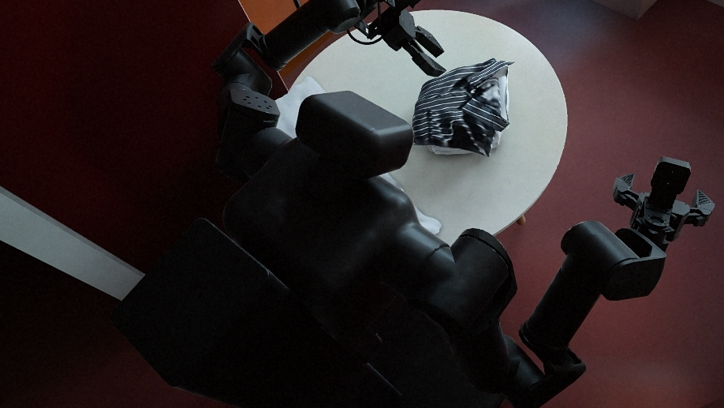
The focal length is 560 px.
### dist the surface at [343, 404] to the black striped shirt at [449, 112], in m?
0.73 meters

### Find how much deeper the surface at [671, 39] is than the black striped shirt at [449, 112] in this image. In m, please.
0.88 meters

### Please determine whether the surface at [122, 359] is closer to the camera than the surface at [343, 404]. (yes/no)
No

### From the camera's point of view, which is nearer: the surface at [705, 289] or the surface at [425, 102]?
The surface at [425, 102]

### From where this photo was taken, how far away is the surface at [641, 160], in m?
2.07 meters

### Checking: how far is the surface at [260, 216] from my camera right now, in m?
0.82 meters

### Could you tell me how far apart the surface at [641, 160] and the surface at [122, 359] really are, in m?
2.11 meters

